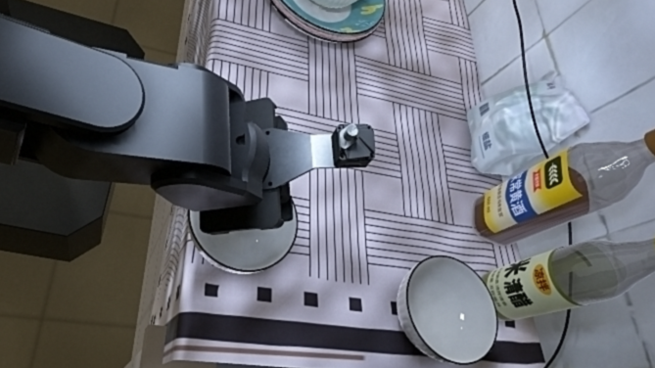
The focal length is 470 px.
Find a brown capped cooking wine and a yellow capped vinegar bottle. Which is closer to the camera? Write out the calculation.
Brown capped cooking wine: pixel (570, 189), depth ≈ 51.0 cm
Yellow capped vinegar bottle: pixel (627, 264), depth ≈ 44.3 cm
Comparison: 44.3 < 51.0
Closer to the camera: yellow capped vinegar bottle
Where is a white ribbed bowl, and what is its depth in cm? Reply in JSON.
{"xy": [442, 328], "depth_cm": 55.2}
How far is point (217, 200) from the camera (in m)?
0.312
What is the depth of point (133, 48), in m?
1.273
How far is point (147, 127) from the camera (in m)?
0.250
